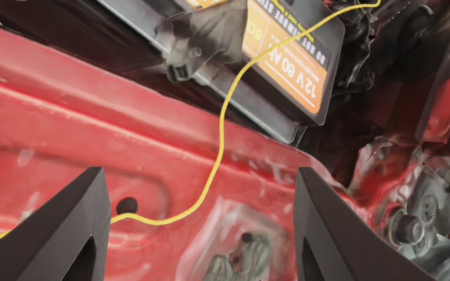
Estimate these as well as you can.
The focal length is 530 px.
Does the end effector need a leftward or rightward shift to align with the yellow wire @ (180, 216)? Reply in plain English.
Left for the yellow wire @ (180, 216).

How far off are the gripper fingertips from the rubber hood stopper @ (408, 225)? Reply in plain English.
The gap is 301mm.

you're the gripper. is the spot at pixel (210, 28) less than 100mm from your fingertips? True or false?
False

